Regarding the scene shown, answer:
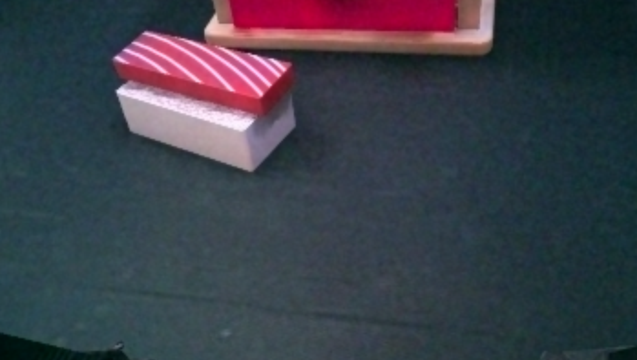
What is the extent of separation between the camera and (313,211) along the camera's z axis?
26.0 cm

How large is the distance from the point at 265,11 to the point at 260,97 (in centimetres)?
9.8

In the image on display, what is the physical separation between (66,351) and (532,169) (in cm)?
21.8

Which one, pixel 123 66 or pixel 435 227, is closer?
pixel 435 227

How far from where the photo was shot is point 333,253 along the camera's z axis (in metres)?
0.242

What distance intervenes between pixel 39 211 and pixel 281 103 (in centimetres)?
10.7

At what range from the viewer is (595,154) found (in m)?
0.268

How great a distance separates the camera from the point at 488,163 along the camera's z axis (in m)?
0.270

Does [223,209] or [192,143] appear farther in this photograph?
[192,143]

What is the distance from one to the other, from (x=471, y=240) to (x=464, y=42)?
0.412 ft

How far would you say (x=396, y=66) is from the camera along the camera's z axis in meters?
0.333

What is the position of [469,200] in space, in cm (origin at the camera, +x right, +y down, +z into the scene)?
(5.9, 0.8, 25.5)

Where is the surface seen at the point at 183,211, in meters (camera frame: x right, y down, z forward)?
(-0.053, 0.012, 0.267)

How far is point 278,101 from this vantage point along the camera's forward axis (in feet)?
0.928

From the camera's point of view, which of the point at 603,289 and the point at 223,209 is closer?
the point at 603,289

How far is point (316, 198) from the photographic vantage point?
26.5cm

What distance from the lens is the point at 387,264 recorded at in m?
0.235
